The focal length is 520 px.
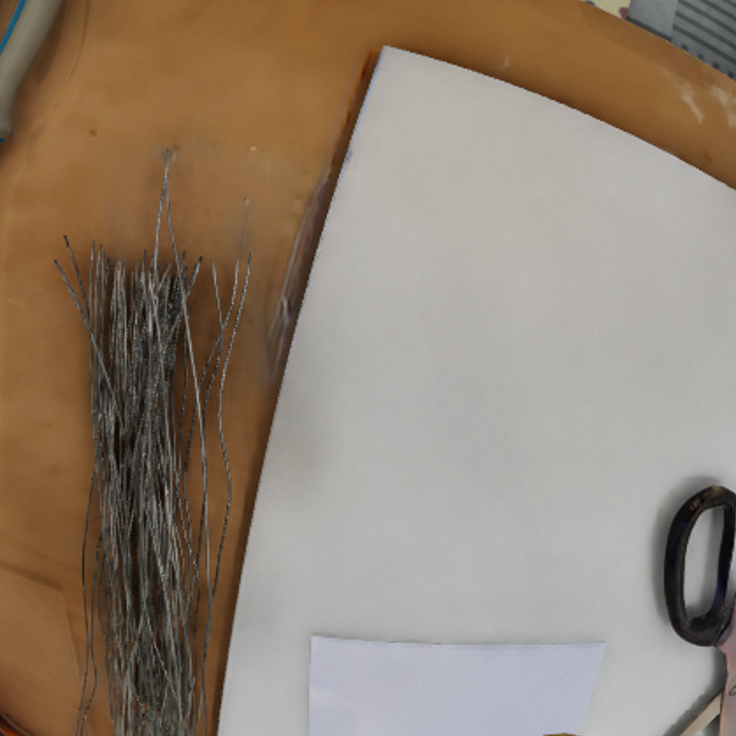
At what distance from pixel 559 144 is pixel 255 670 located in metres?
0.209

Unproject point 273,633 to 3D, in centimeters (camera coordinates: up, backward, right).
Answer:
(-9.4, -16.8, -3.5)

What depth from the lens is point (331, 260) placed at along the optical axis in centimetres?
14.8

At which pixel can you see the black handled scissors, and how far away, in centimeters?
[715,496], 14.2 centimeters

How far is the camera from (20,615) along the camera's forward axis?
18.5cm

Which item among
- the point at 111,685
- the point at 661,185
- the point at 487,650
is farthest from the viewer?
the point at 111,685

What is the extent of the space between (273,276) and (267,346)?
0.071 ft

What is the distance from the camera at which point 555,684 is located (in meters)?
0.163

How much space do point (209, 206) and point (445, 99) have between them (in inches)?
3.07

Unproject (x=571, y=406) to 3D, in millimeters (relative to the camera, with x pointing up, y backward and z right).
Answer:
(-11, -149, 62)

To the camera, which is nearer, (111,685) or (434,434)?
(434,434)

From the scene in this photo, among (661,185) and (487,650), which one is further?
(487,650)

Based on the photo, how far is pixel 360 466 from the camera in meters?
0.156

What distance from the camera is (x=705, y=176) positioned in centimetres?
13.5

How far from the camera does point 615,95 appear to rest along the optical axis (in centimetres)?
13.9

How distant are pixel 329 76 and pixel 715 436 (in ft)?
0.565

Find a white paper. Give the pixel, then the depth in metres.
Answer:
[459,724], 0.168 metres

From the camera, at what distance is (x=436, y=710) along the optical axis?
16.8 cm

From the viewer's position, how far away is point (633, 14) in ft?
1.228
